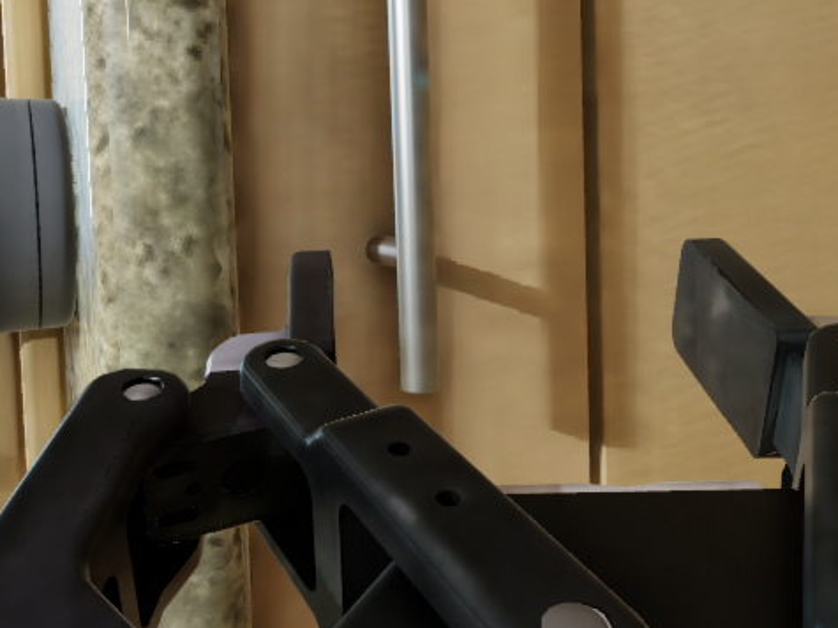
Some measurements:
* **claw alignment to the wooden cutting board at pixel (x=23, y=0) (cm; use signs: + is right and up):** [-14, +3]
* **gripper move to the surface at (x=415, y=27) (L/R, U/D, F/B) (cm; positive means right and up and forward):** [-1, +3, +9]
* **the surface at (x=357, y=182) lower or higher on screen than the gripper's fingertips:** higher
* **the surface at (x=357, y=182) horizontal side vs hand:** left
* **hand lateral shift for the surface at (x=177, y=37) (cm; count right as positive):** -7
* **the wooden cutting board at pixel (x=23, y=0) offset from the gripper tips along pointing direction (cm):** 18
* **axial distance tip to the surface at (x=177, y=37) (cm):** 7
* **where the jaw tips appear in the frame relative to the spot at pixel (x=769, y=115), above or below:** below
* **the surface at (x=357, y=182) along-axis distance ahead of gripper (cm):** 10
